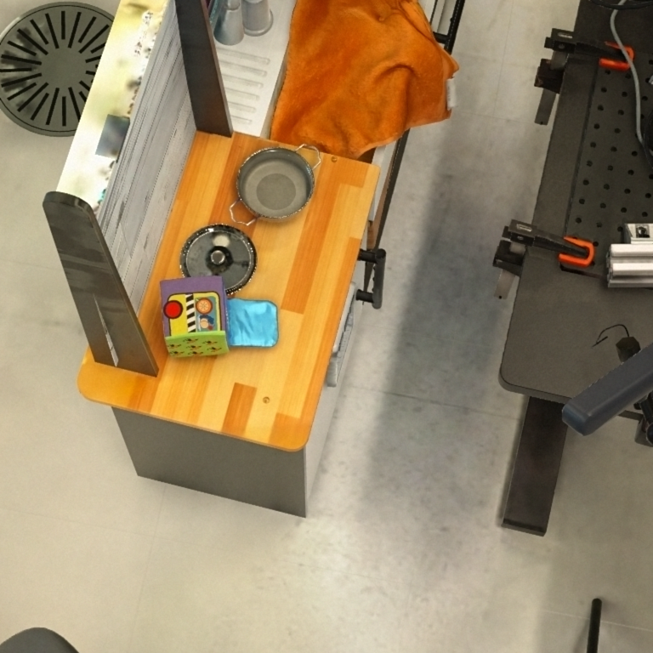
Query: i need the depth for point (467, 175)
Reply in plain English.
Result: Point (467, 175) sits about 9.7ft away.
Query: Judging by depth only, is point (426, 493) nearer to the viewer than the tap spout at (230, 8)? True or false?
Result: False.
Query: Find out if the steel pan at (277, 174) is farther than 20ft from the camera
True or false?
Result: False.
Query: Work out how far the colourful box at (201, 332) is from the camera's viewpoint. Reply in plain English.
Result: That's 7.1ft.
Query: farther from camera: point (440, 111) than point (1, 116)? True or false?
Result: False.
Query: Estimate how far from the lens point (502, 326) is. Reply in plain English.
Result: About 9.4ft from the camera.
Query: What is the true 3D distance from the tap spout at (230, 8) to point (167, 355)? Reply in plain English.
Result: Approximately 1.4ft.
